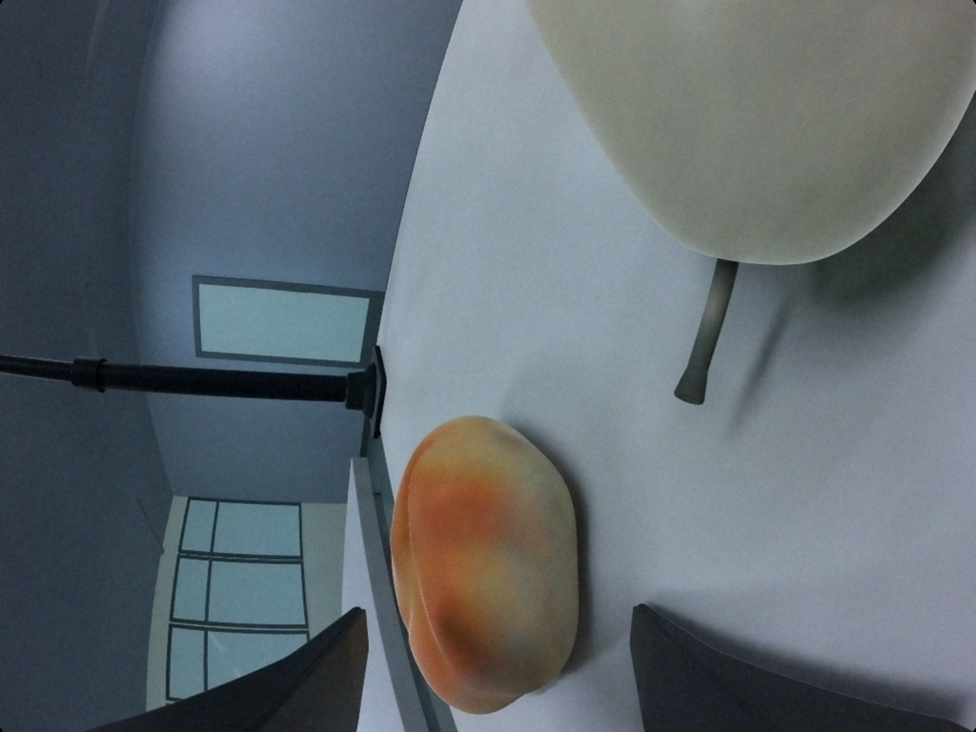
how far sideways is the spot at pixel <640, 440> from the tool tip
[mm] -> 33 mm to the right
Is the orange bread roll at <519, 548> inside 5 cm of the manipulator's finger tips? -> yes
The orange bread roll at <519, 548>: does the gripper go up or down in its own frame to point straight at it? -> up
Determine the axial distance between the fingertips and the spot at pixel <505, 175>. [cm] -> about 6.8 cm
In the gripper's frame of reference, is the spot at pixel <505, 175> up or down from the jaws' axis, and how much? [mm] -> 158 mm up
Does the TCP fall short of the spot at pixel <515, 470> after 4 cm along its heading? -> no
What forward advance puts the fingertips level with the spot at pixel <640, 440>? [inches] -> about 0.2 in
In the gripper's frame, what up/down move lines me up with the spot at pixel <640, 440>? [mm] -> 45 mm up
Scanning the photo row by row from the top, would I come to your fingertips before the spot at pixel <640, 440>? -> no
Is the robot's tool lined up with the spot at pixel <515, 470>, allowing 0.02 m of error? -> no
